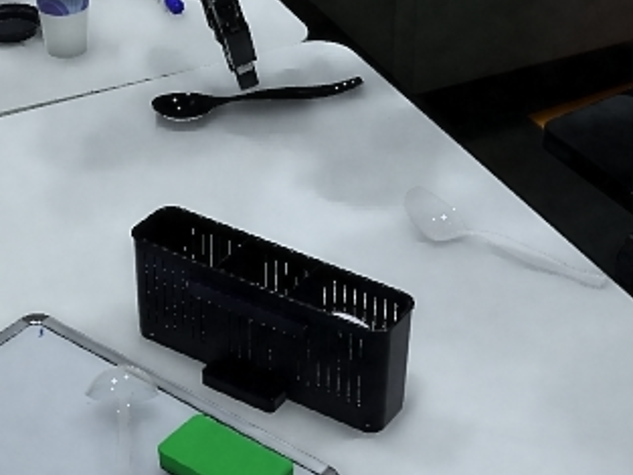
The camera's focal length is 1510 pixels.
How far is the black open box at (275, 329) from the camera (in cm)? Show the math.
Real size ≈ 26.0 cm
Edges: (135, 276), (406, 378)
Size in the image = sqrt((406 - 135)^2 + (378 - 276)^2) = 290 px
Depth = focal length * real size / size in the image = 1510 * 26.0 / 290 = 135.4 cm
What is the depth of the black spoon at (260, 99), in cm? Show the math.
Real size ≈ 22.3 cm
Edges: (153, 109), (345, 92)
Size in the image = sqrt((345 - 153)^2 + (109 - 92)^2) = 193 px
Depth = focal length * real size / size in the image = 1510 * 22.3 / 193 = 174.5 cm
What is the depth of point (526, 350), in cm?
136.2
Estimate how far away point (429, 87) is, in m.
2.902
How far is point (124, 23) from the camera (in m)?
1.913
